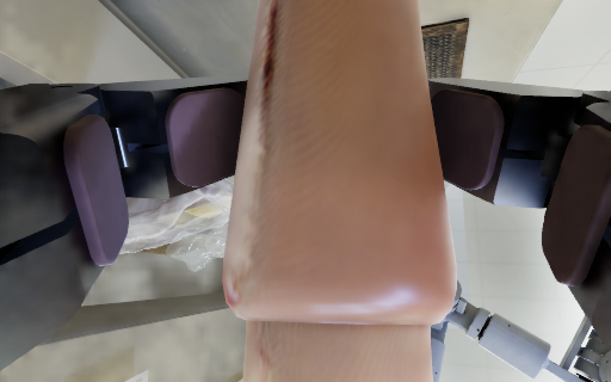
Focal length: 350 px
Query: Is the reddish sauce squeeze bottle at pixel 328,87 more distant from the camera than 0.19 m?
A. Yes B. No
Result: B
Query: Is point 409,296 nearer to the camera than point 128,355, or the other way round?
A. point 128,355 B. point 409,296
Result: B
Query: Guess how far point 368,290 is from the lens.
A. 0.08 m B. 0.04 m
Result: A
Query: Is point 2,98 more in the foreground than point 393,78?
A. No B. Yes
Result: B
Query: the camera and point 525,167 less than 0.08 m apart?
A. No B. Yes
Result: A
